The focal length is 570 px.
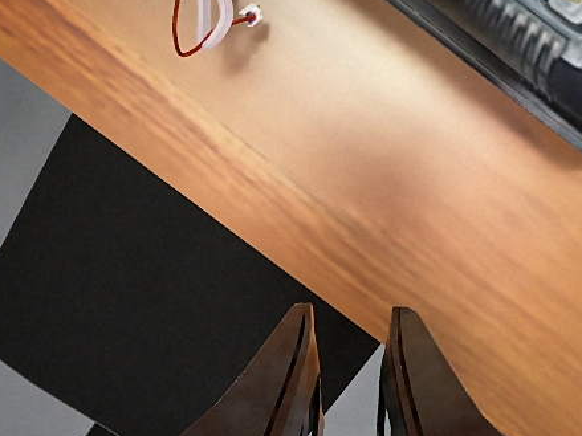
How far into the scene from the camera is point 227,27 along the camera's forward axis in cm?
19.8

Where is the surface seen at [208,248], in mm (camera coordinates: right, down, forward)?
(-80, 31, 576)

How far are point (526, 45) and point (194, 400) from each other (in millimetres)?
526

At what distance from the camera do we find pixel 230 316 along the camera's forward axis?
591mm

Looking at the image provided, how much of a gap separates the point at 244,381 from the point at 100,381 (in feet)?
2.019

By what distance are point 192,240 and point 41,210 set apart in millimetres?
156

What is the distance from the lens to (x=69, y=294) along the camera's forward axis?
0.613 m

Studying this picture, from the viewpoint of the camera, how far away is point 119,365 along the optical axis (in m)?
0.625

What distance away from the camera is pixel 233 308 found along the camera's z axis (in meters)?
0.588

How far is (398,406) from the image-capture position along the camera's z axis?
0.068 m

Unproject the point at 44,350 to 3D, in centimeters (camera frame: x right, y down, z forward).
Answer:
(-26.1, 14.3, 63.6)

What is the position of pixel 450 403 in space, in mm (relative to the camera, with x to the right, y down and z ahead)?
(19, 23, 68)

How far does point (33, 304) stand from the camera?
62.4cm

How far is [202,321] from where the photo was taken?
0.597 meters

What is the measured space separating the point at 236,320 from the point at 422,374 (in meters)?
0.527

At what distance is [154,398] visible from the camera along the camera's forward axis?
0.630 m

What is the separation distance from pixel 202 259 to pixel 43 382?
0.796ft
